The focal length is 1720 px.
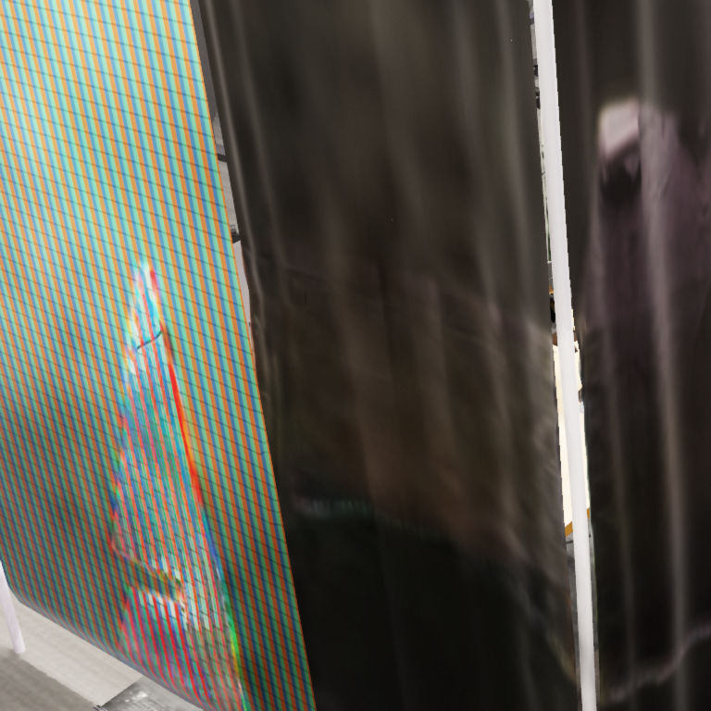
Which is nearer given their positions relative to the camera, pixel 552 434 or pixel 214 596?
pixel 552 434

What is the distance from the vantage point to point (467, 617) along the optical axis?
3593mm

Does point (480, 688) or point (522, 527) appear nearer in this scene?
point (522, 527)

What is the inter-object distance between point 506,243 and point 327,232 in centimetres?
52.5

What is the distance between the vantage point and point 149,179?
3.283 m

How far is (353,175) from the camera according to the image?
3.192 metres

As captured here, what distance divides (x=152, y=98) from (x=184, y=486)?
94.5 cm

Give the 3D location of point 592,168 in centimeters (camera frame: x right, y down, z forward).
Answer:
(38.7, -30.7, 280.9)

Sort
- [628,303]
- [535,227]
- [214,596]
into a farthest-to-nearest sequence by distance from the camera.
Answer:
[214,596], [628,303], [535,227]

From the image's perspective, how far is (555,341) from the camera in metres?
3.735

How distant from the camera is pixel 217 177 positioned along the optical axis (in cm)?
312.3

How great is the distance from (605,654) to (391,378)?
67.7 cm

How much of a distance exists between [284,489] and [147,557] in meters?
0.448

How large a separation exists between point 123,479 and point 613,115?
63.04 inches

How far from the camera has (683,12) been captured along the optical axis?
2.837 meters

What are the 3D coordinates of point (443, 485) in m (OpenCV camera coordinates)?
(0.177, 0.260, 3.439)

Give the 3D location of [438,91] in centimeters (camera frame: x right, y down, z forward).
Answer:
(14.1, -44.9, 291.5)

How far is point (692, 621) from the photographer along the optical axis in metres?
3.489

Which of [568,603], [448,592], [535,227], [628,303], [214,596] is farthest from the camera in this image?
[214,596]

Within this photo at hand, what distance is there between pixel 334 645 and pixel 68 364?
0.870 m

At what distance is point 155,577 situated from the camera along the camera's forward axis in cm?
400.6

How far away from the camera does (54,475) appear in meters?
4.129

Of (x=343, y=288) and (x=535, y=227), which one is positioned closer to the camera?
(x=535, y=227)
